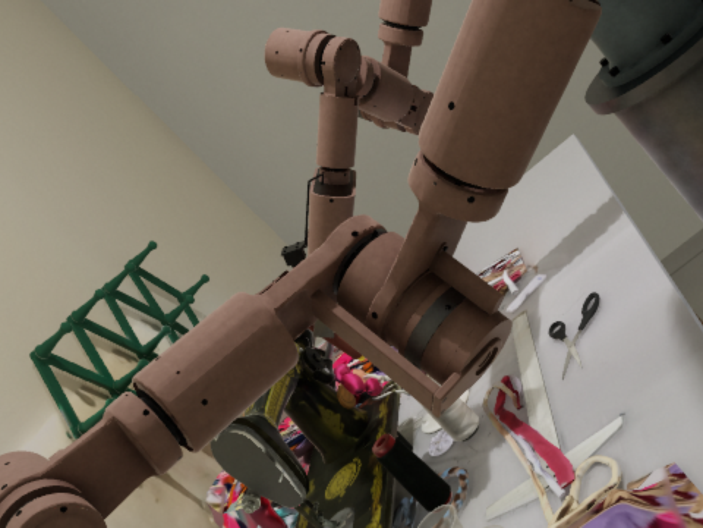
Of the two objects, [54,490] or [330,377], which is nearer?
[54,490]

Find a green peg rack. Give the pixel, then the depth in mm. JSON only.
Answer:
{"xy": [106, 380], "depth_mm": 1566}

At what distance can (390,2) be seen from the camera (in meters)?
1.200

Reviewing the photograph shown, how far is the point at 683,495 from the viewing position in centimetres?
77.8

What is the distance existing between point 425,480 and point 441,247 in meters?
0.589

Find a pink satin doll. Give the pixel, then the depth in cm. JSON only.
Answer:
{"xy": [353, 383], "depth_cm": 133.4}

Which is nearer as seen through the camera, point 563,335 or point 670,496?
point 670,496

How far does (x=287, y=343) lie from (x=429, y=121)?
0.578 feet

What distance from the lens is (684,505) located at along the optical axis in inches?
30.06

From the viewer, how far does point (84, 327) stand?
5.363 feet

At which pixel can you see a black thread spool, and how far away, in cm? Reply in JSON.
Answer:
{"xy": [410, 471], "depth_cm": 109.2}

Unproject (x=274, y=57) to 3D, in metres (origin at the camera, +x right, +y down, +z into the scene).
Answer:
(-0.090, -0.242, 1.015)

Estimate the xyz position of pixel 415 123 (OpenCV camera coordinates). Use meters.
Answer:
(0.092, -0.201, 1.233)

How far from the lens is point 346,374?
134.5 cm

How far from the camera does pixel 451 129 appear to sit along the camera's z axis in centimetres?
51.7

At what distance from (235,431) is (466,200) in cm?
63.4

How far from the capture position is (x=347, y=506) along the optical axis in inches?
45.37

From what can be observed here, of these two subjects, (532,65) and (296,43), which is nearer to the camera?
(532,65)

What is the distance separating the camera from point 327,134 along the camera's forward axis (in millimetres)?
1006

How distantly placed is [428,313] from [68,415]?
1.028 m
